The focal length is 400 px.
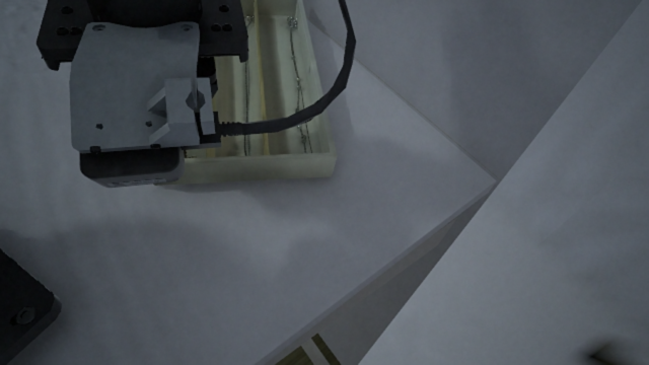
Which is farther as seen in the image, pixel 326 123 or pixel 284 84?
pixel 284 84

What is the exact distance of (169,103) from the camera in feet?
0.521

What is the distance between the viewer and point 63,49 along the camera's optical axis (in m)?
0.196

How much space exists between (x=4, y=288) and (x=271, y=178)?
0.173 meters

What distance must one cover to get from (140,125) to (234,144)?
0.148 m

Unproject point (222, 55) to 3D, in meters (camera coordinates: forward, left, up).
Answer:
(0.225, 0.057, 0.071)

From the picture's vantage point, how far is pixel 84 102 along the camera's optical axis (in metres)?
0.175

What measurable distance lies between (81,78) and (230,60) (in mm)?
224

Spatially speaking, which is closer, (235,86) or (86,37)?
(86,37)

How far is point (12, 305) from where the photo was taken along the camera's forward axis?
0.710 ft

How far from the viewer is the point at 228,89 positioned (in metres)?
0.363

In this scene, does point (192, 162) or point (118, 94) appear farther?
point (192, 162)

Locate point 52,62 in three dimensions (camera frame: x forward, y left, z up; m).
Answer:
(0.200, 0.135, 0.059)

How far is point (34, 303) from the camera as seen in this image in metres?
0.218

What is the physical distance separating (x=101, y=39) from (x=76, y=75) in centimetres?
2.5

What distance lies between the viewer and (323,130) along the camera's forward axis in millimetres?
320

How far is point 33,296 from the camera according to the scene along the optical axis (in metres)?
0.221

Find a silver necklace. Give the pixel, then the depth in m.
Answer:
(291,17), 0.436 m
